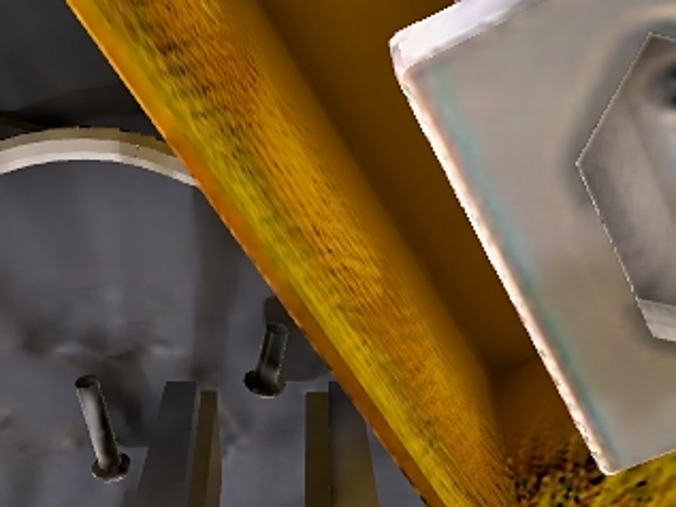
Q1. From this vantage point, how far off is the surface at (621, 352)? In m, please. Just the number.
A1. 0.119

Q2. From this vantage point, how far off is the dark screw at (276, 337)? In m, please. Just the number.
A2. 0.175

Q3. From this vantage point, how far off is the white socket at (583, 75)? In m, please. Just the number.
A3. 0.103

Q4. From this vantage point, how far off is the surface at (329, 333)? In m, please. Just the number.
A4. 0.124

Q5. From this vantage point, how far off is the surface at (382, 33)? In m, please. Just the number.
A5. 0.152

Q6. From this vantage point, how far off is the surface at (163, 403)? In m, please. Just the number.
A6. 0.168

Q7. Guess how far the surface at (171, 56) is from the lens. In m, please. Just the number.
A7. 0.115

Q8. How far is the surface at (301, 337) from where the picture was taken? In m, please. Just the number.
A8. 0.181

